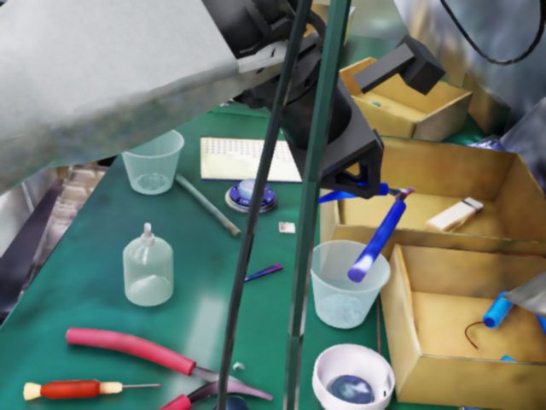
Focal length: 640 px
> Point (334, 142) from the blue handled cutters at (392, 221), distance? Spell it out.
Ten centimetres.
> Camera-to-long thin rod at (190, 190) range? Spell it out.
Seventy-six centimetres.
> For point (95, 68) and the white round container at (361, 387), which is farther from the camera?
The white round container at (361, 387).
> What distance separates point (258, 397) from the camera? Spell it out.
Fifty-two centimetres.
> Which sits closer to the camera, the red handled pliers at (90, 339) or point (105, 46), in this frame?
Point (105, 46).
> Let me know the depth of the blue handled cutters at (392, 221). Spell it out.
Fifty-six centimetres.
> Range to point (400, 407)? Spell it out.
Fifty-three centimetres.
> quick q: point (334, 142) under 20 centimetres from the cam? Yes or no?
No.
